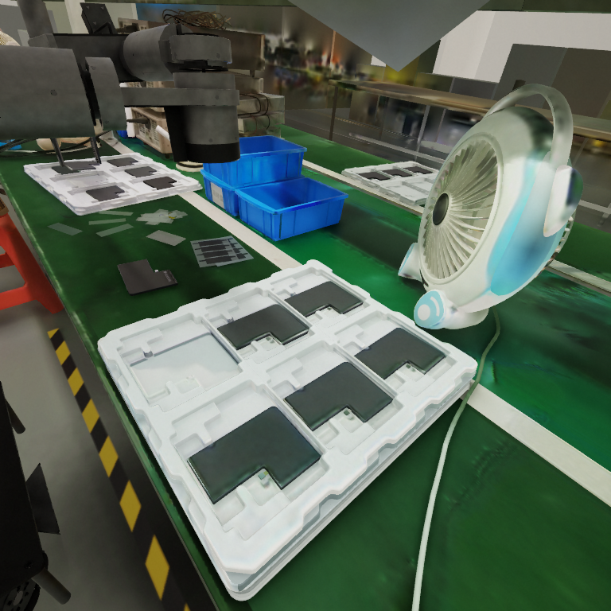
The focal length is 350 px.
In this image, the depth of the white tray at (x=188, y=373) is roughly 0.358 metres.
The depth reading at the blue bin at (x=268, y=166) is 0.732 metres.
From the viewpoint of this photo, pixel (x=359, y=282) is 0.579 metres away.
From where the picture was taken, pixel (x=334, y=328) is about 0.421 metres away.
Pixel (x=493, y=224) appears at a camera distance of 0.369 metres.
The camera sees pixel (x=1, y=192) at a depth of 0.929 metres.
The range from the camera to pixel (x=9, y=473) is 0.678 metres.
